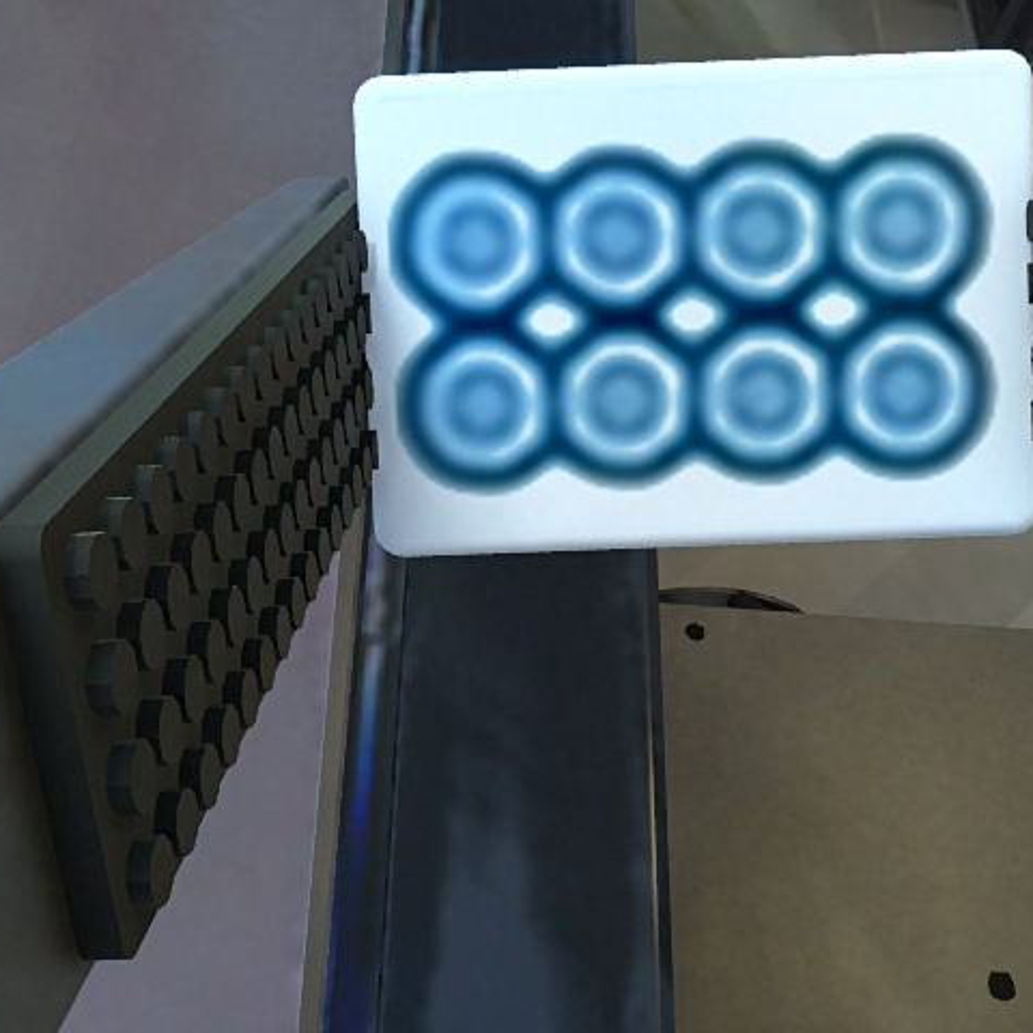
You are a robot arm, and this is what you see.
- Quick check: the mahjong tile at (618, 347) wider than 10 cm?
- no
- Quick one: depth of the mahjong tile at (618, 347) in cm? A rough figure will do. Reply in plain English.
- Approximately 12 cm.
